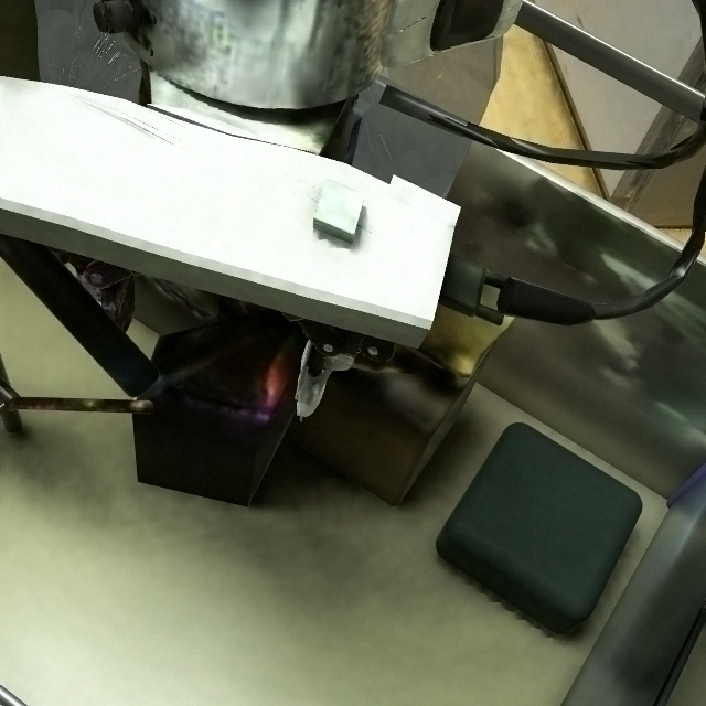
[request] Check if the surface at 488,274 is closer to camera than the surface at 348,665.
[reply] yes
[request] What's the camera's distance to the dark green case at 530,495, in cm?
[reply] That's 48.8cm.
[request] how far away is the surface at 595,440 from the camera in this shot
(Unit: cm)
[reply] It's roughly 54.6cm from the lens.
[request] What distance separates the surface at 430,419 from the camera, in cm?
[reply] Close to 44.5cm.
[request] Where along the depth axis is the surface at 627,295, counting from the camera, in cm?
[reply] About 45.5cm from the camera.
